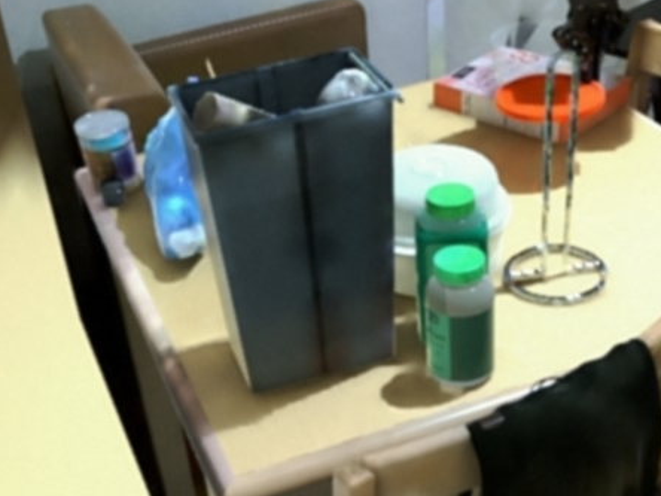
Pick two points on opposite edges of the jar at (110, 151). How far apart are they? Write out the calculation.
Physical size ≈ 8.0 cm
Edges: (85, 158), (133, 146)
Size in the image = sqrt((133 - 85)^2 + (158 - 146)^2) = 49 px
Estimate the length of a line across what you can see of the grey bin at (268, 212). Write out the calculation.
Physical size ≈ 37.4 cm
Edges: (277, 62), (353, 369)
Size in the image = sqrt((353 - 277)^2 + (369 - 62)^2) = 316 px
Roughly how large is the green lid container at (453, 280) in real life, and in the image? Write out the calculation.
Physical size ≈ 16.8 cm
Edges: (460, 246), (460, 387)
Size in the image = 387 - 246 = 141 px
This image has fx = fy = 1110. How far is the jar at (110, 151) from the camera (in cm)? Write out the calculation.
Depth = focal length * physical size / size in the image = 1110 * 8.0 / 49 = 181.2 cm
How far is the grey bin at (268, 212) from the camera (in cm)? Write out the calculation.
Depth = focal length * physical size / size in the image = 1110 * 37.4 / 316 = 131.4 cm
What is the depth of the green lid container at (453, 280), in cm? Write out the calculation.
Depth = focal length * physical size / size in the image = 1110 * 16.8 / 141 = 132.3 cm
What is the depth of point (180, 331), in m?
1.484
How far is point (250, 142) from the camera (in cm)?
114.4
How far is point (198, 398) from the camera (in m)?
1.363
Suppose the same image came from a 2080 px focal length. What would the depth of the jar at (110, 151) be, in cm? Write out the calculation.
Depth = focal length * physical size / size in the image = 2080 * 8.0 / 49 = 339.6 cm
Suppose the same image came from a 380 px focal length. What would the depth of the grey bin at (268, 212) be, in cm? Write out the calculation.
Depth = focal length * physical size / size in the image = 380 * 37.4 / 316 = 45.0 cm
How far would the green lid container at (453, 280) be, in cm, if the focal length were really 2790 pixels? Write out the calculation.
Depth = focal length * physical size / size in the image = 2790 * 16.8 / 141 = 332.4 cm
